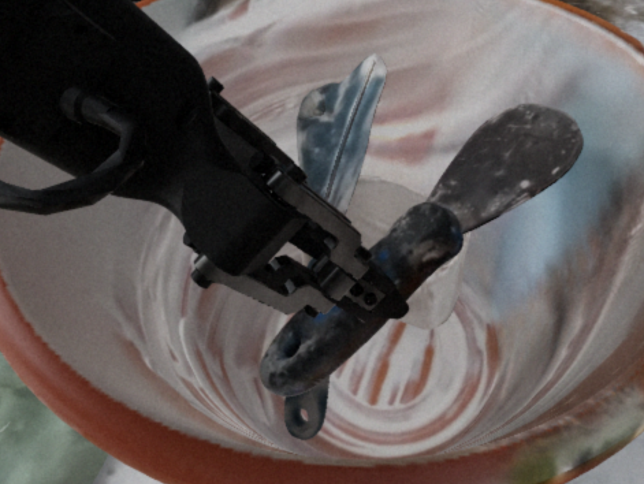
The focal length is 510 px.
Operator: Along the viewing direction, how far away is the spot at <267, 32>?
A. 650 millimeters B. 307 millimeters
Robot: B
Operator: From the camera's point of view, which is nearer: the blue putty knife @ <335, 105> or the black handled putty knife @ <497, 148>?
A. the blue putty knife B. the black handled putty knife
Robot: B
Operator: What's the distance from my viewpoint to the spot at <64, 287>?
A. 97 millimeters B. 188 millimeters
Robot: B
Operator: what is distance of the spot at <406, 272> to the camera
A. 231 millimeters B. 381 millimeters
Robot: A
